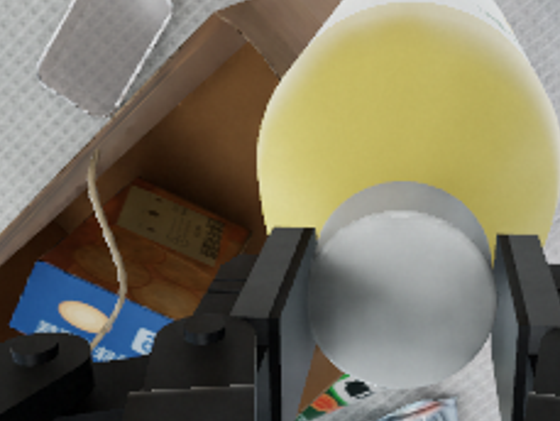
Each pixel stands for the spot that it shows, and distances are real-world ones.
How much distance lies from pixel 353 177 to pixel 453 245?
3.2cm

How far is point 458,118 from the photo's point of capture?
175mm

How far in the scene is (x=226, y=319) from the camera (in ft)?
0.395

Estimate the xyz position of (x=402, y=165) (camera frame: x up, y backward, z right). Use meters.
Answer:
(0.008, -0.166, 0.022)

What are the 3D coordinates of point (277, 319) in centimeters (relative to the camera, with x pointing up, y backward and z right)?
(-1.4, -12.3, 0.0)

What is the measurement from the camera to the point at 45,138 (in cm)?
71.1

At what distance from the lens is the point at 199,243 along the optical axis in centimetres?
63.7

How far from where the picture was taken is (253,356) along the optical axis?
111 mm

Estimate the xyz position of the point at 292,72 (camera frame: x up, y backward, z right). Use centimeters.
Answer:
(3.1, -21.0, 0.3)

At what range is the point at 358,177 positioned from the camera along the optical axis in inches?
6.63

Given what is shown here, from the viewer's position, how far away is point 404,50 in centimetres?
18.7

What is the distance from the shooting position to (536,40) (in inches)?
24.76

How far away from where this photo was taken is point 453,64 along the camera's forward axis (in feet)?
0.601
